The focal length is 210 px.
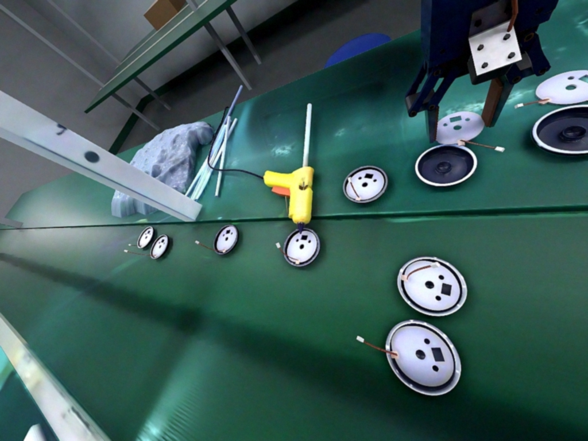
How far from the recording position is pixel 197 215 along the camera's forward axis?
508 millimetres

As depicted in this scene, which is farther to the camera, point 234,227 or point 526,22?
point 234,227

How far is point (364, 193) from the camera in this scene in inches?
12.33

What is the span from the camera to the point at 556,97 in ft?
0.83

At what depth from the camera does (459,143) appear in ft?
0.86

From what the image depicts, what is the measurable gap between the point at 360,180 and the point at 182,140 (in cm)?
55.9

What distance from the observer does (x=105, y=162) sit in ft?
1.18

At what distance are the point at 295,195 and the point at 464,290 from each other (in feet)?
0.83

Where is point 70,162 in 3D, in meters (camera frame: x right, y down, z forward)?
(-0.352, -0.091, 0.327)

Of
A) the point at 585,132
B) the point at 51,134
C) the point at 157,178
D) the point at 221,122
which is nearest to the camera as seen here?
the point at 585,132

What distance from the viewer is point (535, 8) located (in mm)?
157

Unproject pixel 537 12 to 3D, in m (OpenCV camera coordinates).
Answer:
(0.187, -0.159, 0.159)

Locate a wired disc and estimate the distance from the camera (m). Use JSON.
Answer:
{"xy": [407, 348], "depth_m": 0.227}

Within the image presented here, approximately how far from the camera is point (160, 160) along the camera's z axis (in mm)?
653

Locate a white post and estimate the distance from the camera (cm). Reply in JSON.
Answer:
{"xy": [39, 138], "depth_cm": 29.6}

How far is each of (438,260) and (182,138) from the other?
2.283ft

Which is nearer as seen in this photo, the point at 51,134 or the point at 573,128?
the point at 573,128

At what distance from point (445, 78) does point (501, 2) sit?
58 mm

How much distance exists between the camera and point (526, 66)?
20.0cm
